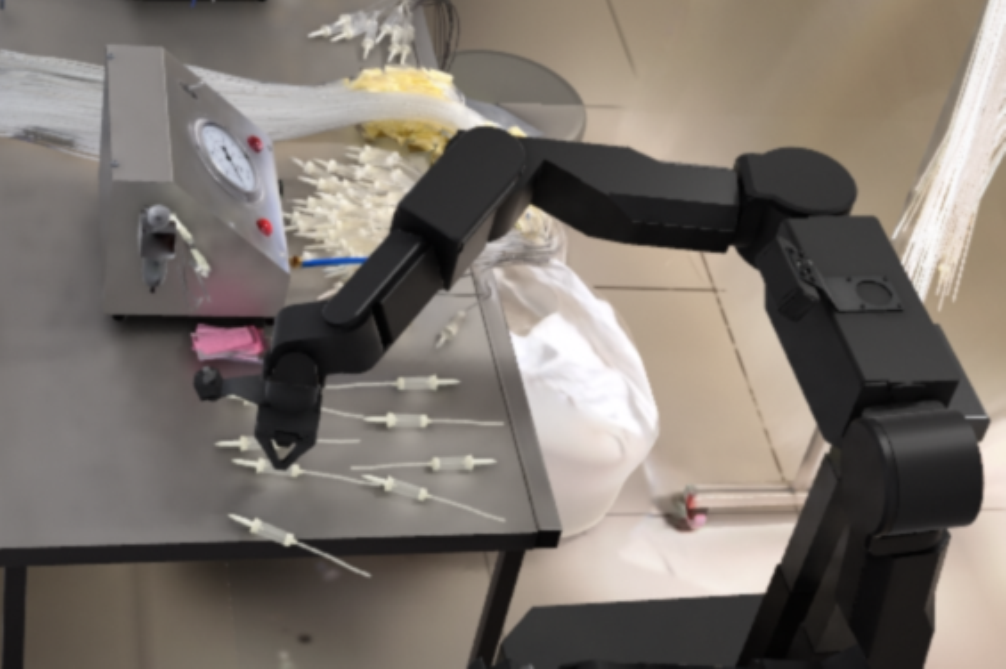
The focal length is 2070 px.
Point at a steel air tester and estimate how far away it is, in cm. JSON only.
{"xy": [162, 157], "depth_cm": 236.1}
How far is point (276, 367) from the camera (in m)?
2.183
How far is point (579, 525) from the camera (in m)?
3.373
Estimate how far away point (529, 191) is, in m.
2.342
